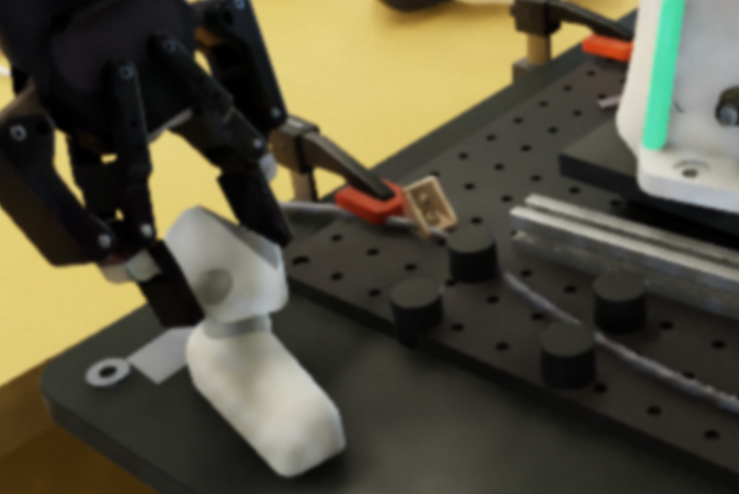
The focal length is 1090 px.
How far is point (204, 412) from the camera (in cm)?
46.9
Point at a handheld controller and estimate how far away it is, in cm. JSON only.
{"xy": [229, 285], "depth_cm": 44.7}
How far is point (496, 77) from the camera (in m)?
0.811
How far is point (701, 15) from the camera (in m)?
0.456
